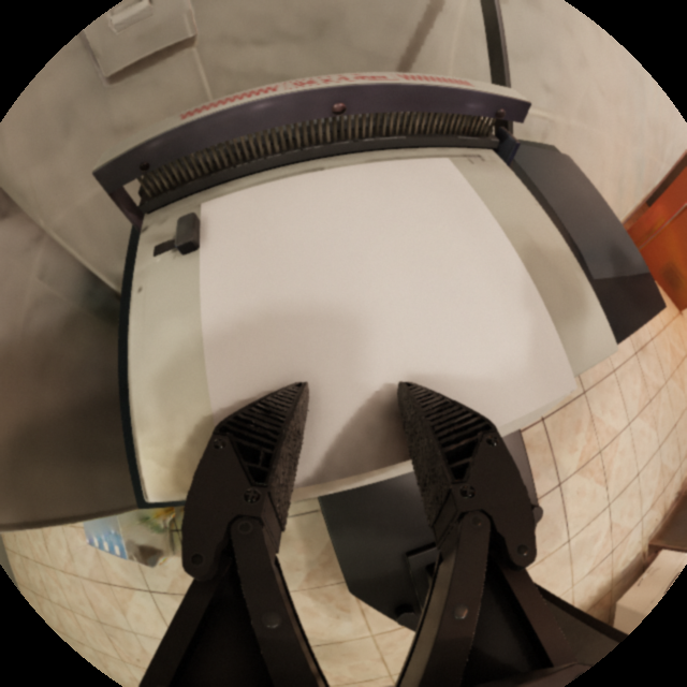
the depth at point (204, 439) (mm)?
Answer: Roughly 131 mm
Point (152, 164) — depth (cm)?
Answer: Roughly 13.8 cm
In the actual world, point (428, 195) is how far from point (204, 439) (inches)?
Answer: Roughly 8.6 in
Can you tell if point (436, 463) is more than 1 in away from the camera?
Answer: Yes
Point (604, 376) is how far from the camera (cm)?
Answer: Roughly 97.8 cm
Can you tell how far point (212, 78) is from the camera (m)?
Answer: Roughly 0.202 m
